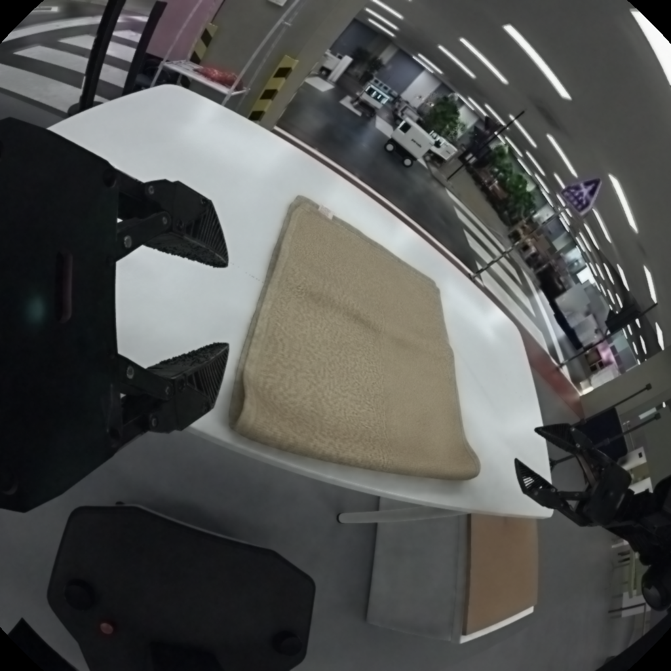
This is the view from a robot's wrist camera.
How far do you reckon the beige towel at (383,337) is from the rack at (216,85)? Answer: About 1935 mm
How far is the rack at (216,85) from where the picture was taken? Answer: About 1318 mm
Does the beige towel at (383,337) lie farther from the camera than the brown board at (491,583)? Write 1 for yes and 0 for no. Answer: 0
